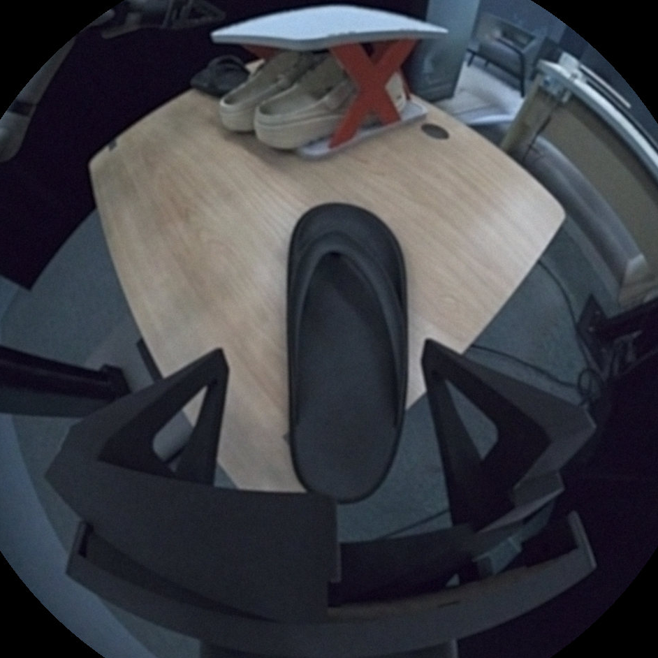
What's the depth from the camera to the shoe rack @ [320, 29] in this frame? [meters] about 0.163 m
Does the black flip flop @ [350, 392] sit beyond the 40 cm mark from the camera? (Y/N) N
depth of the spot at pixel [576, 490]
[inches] about 24.2 in
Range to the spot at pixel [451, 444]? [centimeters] about 9.0 cm
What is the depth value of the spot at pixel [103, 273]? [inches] about 39.6 in
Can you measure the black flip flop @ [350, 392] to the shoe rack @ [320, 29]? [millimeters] about 382 mm
